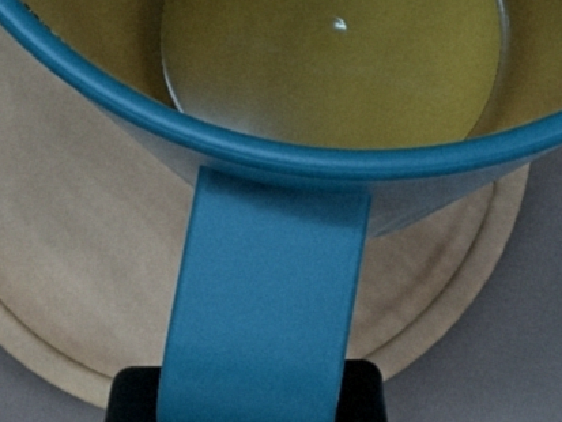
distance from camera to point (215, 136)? ~74 mm.
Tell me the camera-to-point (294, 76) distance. ~161 mm.
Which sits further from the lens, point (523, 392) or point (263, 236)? Point (523, 392).
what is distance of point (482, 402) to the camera ~202 mm.
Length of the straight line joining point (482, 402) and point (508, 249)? ~34 mm.
